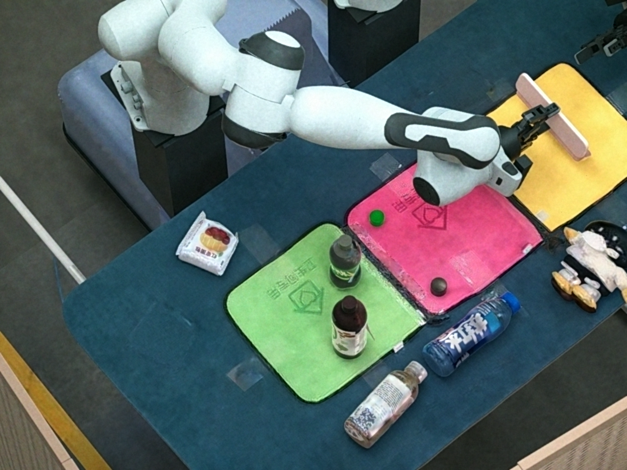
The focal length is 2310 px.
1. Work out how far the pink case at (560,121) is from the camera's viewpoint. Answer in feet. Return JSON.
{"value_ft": 14.8}
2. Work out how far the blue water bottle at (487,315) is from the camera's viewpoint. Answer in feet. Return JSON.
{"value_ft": 14.4}
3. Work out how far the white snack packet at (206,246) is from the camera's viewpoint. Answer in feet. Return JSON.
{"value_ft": 14.8}
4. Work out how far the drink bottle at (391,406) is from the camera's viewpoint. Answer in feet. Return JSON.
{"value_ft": 14.1}
